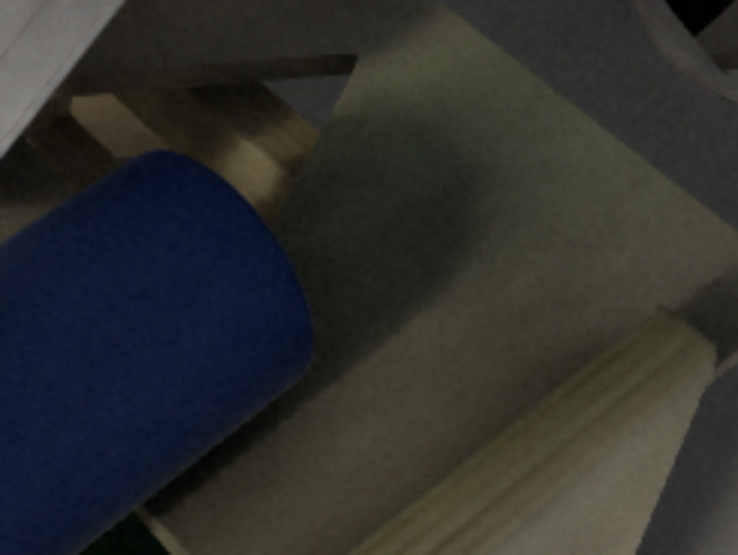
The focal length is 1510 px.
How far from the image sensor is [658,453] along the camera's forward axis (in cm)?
16.3

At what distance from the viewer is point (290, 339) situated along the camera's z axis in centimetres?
14.6

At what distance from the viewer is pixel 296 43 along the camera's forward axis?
201 millimetres

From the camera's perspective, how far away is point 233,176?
20.3cm

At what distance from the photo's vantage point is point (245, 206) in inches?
5.67

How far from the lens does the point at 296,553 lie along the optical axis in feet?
0.498

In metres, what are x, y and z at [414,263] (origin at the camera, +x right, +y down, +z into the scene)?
(0.005, -0.002, 0.178)

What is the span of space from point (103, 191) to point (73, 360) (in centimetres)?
2.0

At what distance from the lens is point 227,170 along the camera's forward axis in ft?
0.666

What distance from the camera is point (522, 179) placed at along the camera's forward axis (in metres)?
0.188

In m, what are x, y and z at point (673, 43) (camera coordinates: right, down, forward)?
(0.080, -0.061, 0.398)

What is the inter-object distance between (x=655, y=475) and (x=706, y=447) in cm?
15.8

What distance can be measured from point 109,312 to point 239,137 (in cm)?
6.5
